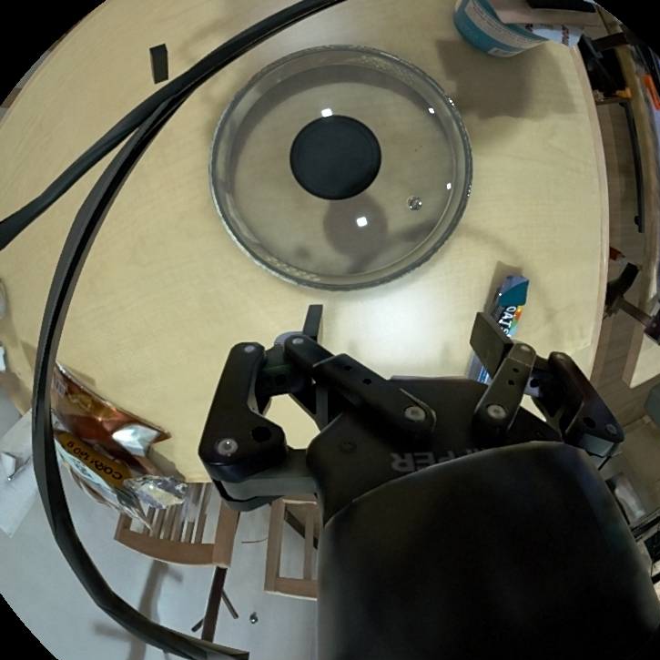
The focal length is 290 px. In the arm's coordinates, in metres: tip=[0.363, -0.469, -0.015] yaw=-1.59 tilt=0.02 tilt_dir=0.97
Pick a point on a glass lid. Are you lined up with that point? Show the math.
Glass lid: pixel (350, 131)
Spot straight below the gripper: (385, 277)
Gap right in the image ≈ -0.032 m
Gap up in the image ≈ 0.105 m
Image right, in the arm's axes = (cos(yaw), sin(yaw)) = (cos(-1.59), sin(-1.59)) = (-0.019, -1.000)
Image up, in the arm's axes = (-sin(yaw), cos(yaw)) = (1.000, -0.019)
Move = gap right × image right + gap up × image up = -0.032 × (-0.019, -1.000) + 0.105 × (1.000, -0.019) = (0.106, 0.030) m
New position = tip + move = (0.363, -0.469) + (0.106, 0.030) = (0.469, -0.439) m
Length of the move = √(0.106² + 0.030²) = 0.110 m
Lined up (within 0.02 m)? 0.110 ≥ 0.02, so no
